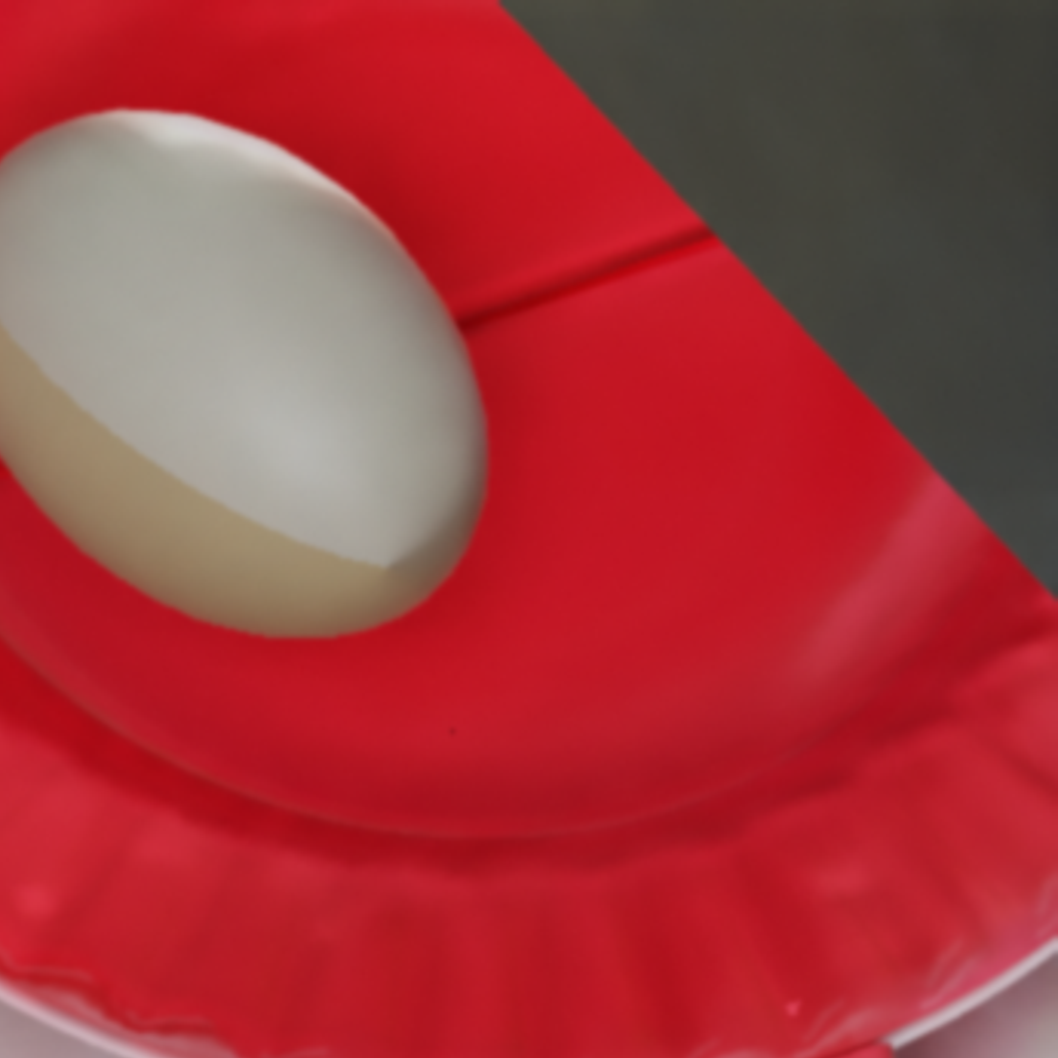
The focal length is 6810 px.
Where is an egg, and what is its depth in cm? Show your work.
Pixel: (216, 455)
Edges: (3, 158), (435, 590)
Span in pixels = sqrt((435 - 3)^2 + (590 - 158)^2) = 611 px
Actual span ≈ 5.4 cm
Distance = focal length * actual span / span in pixels = 6810 * 5.4 / 611 = 60.2 cm
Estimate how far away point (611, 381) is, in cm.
61.6
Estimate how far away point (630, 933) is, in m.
0.571
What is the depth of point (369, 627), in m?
0.587
